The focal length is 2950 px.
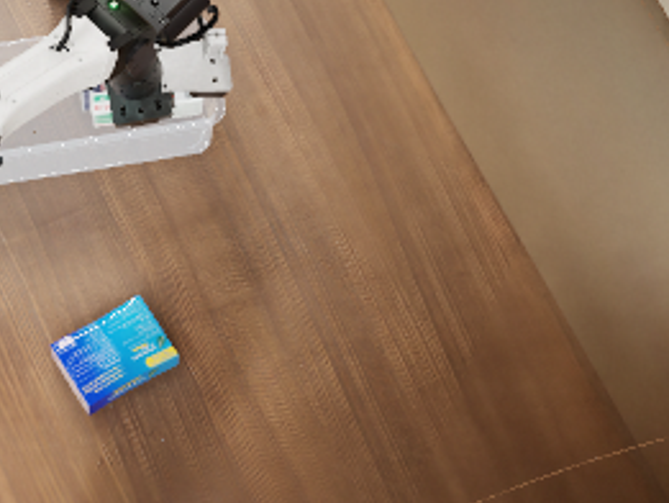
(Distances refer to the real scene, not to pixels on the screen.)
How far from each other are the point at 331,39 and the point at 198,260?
1.002 ft

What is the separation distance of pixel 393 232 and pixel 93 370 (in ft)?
1.21

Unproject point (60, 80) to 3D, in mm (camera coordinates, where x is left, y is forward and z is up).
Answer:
(265, 2850, 165)

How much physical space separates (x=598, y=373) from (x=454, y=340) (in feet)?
0.52

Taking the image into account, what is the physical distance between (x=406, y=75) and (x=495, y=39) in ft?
0.99

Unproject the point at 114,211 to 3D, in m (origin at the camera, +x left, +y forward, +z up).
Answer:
(0.241, 3.214, 0.043)

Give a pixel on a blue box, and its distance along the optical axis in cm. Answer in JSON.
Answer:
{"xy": [116, 350], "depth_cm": 312.0}

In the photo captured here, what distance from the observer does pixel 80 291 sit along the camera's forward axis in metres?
3.18

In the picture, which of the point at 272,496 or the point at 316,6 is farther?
the point at 316,6

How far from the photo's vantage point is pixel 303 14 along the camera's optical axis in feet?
10.88

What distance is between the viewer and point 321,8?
3.32 meters

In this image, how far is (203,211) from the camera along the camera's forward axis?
3.22m

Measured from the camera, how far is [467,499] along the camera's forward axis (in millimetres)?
3115

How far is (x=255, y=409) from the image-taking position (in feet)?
10.30

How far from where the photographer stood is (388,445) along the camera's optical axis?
313.2cm

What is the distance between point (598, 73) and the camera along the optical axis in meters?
2.77
